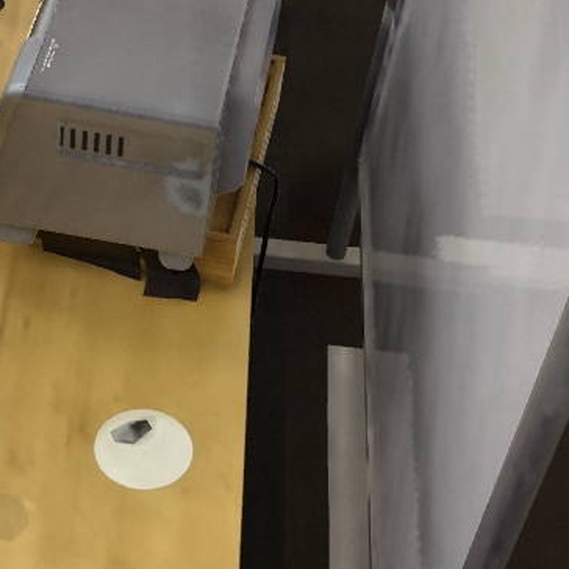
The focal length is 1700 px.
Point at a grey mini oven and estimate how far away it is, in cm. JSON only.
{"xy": [107, 50], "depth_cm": 158.2}
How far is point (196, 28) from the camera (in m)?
1.62
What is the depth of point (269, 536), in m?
2.39
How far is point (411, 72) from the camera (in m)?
2.15
